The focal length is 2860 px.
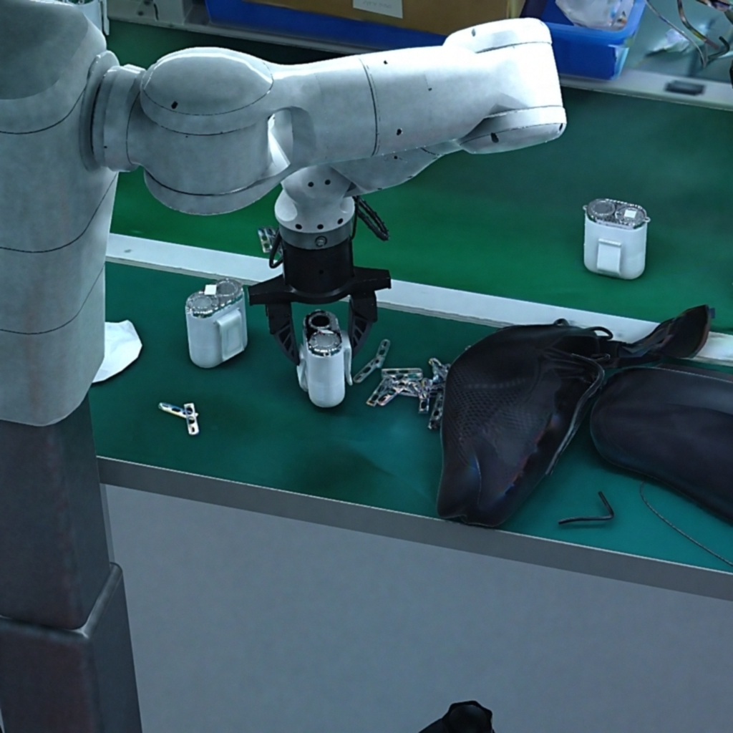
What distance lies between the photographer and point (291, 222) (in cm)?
290.5

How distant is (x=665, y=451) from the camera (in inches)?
115.06

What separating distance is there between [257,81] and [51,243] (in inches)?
9.41

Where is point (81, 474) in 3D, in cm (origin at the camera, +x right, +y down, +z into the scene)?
(-28.8, 10.9, 288.3)

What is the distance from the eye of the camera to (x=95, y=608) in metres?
3.00

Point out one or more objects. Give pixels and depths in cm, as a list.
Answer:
- black bag (520,384): 296.9 cm

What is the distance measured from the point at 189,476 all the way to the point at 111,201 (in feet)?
1.39

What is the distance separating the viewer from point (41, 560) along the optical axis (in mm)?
2913

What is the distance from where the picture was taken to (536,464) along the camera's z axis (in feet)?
9.57

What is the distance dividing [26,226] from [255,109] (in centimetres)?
23.6

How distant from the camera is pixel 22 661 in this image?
3.02 m

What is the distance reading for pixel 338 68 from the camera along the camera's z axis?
8.393ft

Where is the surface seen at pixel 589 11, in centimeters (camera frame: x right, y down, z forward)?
(26.5, -42.3, 340.4)

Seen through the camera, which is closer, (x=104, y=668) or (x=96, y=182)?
(x=96, y=182)

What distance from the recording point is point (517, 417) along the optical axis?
9.634 ft

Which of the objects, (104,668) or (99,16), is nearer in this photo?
(104,668)

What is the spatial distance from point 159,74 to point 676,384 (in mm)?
738

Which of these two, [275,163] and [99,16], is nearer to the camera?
[275,163]
